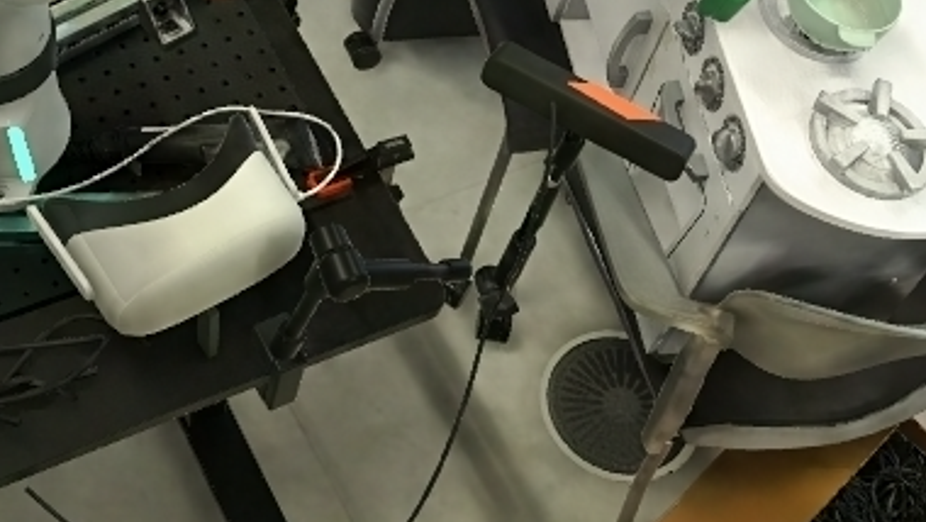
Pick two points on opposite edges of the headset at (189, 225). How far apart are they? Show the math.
Actual size ≈ 20.3 cm
Endpoints: (70, 279), (292, 179)
Size in the image = √((292 - 70)² + (279 - 179)²) = 243 px
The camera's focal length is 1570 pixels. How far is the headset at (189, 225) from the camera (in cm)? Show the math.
Depth = focal length · actual size / size in the image = 1570 · 20.3 / 243 = 131.2 cm
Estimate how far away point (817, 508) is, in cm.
185.9
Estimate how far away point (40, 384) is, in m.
1.34
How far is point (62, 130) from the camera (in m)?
1.40
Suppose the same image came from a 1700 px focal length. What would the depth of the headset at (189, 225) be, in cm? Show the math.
Depth = focal length · actual size / size in the image = 1700 · 20.3 / 243 = 142.0 cm
